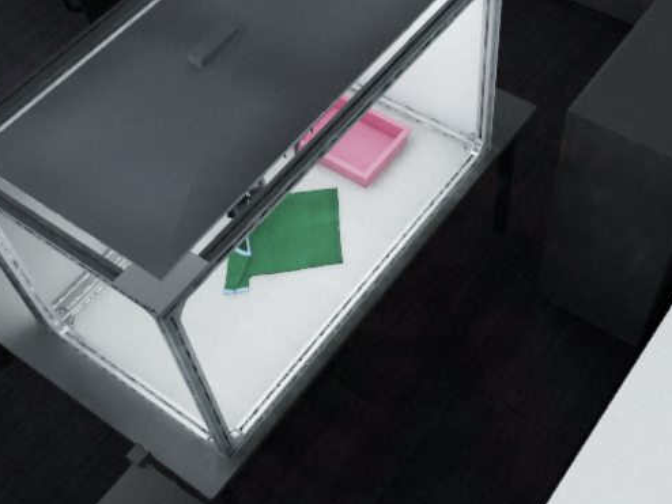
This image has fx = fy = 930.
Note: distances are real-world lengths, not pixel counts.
The distance separating pixel 116,132 and pixel 138,108 is roughly 0.09 meters.
From the lens, pixel 467,139 is about 3.25 meters away.
Of the two, pixel 10,295 and pixel 223,431, the farther is pixel 10,295.
The Euclidean distance from pixel 467,139 to pixel 10,295 measures 1.62 meters.
